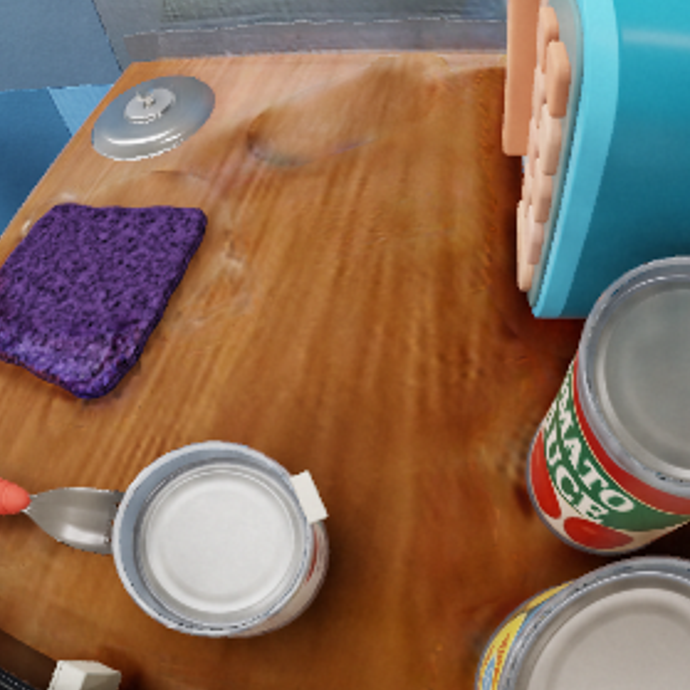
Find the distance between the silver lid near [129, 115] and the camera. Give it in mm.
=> 323 millimetres
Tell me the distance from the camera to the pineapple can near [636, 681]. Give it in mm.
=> 114 millimetres
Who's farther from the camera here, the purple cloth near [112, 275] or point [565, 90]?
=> the purple cloth near [112, 275]
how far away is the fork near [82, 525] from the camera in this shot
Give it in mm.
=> 202 millimetres
